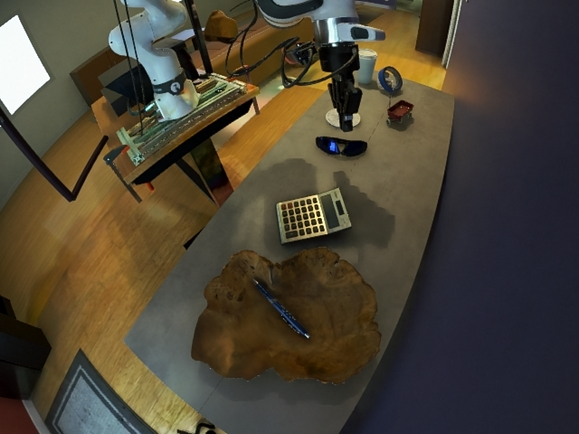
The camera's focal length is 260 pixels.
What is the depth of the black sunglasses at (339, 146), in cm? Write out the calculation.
True size ≈ 13.2 cm
Edge pixels: (315, 144), (366, 150)
Size in the image = √((366 − 315)² + (150 − 144)²) = 51 px
Depth = focal length × true size ÷ size in the image = 260 × 13.2 ÷ 51 = 67.3 cm
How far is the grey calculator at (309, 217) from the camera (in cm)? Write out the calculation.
True size ≈ 14.4 cm
Edge pixels: (277, 226), (346, 209)
Size in the image = √((346 − 277)² + (226 − 209)²) = 71 px
Depth = focal length × true size ÷ size in the image = 260 × 14.4 ÷ 71 = 52.7 cm
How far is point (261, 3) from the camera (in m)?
0.326
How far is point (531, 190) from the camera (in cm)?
15.7
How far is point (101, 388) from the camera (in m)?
0.946
